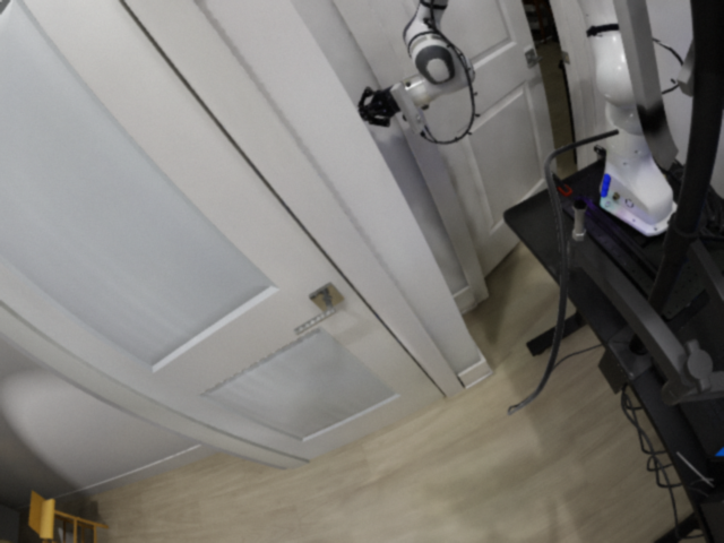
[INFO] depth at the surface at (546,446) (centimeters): 106.9
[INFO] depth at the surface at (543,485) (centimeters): 97.6
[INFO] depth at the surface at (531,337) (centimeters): 138.9
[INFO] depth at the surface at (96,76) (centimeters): 36.2
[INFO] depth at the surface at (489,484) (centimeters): 108.5
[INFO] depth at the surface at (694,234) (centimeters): 24.2
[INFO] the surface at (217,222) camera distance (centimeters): 61.0
